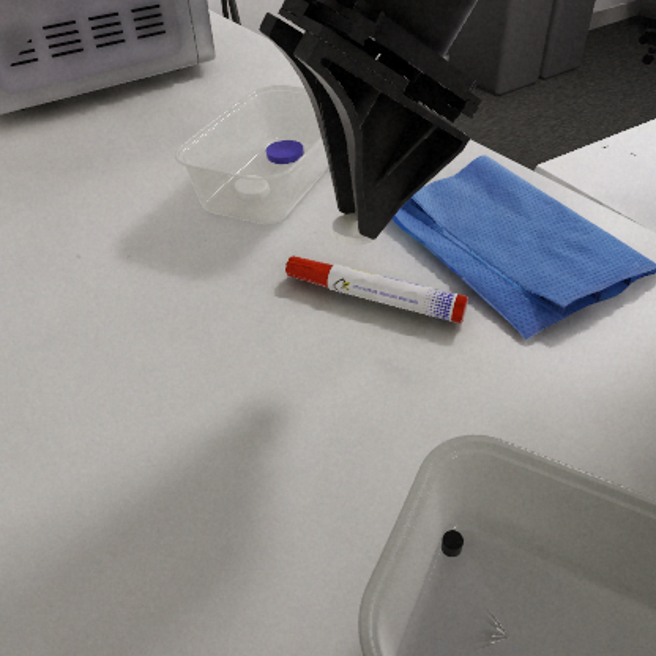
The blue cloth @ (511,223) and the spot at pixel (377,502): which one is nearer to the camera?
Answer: The spot at pixel (377,502), I think.
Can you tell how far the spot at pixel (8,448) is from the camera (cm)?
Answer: It's 34.0 centimetres away.
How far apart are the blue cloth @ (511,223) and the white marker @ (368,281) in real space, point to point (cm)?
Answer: Straight line: 14.8 centimetres.
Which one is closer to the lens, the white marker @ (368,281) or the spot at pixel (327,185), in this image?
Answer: The closer one is the white marker @ (368,281).
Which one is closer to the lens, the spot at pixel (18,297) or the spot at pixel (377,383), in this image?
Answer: The spot at pixel (377,383) sits closer.
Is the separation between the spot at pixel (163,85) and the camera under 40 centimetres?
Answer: No
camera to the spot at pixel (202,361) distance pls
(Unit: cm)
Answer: Close to 37.9 centimetres.
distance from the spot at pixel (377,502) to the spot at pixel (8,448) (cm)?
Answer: About 21.0 centimetres apart.
